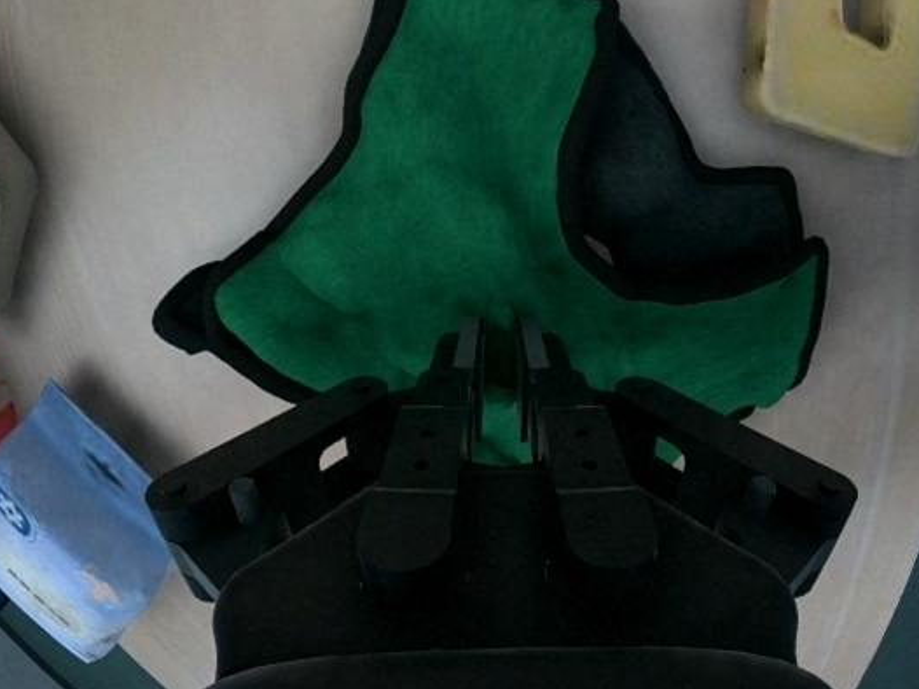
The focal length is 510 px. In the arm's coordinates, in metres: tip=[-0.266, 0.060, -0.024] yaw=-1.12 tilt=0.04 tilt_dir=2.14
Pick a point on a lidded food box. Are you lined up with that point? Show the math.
Lidded food box: pixel (16, 186)
Spot straight below the gripper: (502, 314)
Error right in the picture ≈ -0.222 m
Error up in the picture ≈ 0.064 m
Picture right, in the arm's axes = (cos(yaw), sin(yaw)) = (cos(-1.12), sin(-1.12)) = (0.436, -0.900)
Picture up, in the arm's axes = (-sin(yaw), cos(yaw)) = (0.900, 0.436)
Move = error right × picture right + error up × picture up = -0.222 × (0.436, -0.900) + 0.064 × (0.900, 0.436) = (-0.039, 0.228) m
New position = tip + move = (-0.266, 0.060) + (-0.039, 0.228) = (-0.305, 0.288) m
Length of the move = √((-0.039)² + 0.228²) = 0.231 m
Lined up (within 0.02 m)? 0.231 ≥ 0.02, so no
